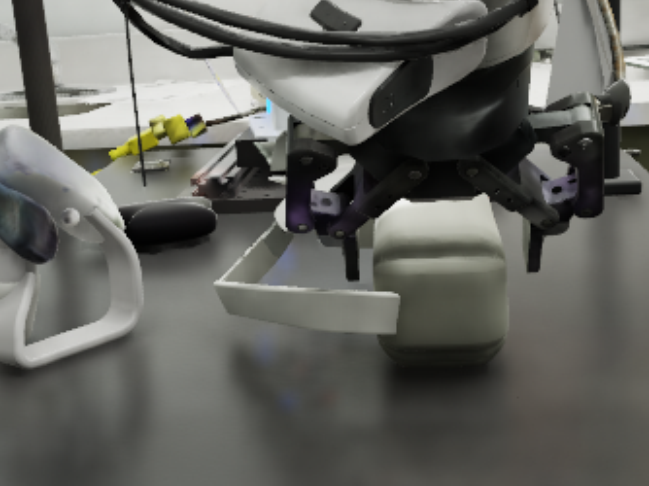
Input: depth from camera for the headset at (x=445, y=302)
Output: 55.1 centimetres
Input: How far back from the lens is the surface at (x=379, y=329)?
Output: 55.3 centimetres
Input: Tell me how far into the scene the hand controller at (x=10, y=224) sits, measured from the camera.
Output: 60.7 centimetres
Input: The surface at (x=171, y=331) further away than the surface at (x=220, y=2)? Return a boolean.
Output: False
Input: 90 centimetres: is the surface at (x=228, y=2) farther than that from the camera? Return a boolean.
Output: True
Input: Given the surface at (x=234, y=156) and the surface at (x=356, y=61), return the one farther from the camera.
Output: The surface at (x=234, y=156)
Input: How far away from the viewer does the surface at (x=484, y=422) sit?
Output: 51.4 centimetres
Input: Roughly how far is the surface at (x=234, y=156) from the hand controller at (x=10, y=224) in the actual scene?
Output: 51.4 centimetres
